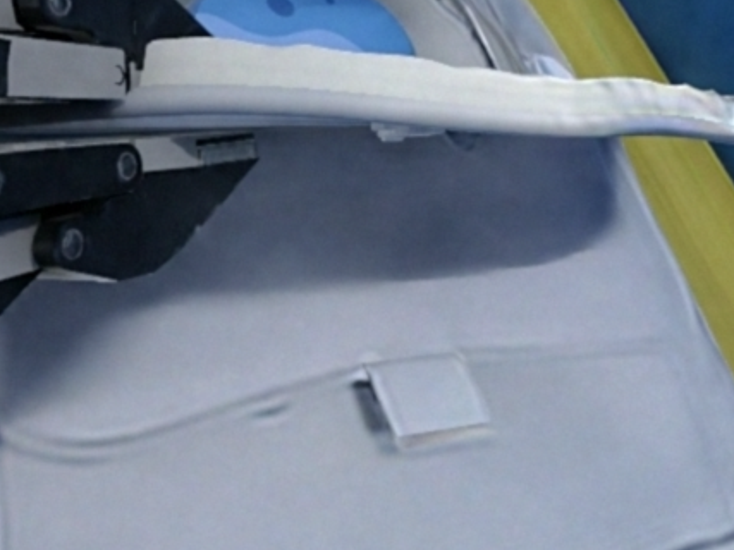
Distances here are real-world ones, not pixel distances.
Distance of pixel (146, 492) relative to pixel (320, 191)? Tell me briefly. As the crow flies, pixel (320, 191) to pixel (146, 492) is 0.094 meters.
How far is pixel (717, 425) from me, looking through this camera? Tell me briefly. The z-distance from the camera to pixel (717, 425) is 0.249 meters.
Estimate the camera's range to pixel (535, 57). Tell me briefly. The depth of pixel (535, 57) is 0.386 meters.
From the camera, how far is pixel (466, 468)? Tell me briefly. Pixel (466, 468) sits 0.218 meters from the camera.
In this image, which is closer: pixel (93, 7) or pixel (320, 191)? Use a full sentence. When pixel (93, 7) and pixel (320, 191) are compared by distance to the camera, the closer is pixel (93, 7).
What's the as-the-crow-flies distance from pixel (422, 360) to pixel (466, 468)? Use a full sentence. A string stretched from pixel (422, 360) to pixel (466, 468) would measure 0.031 meters.
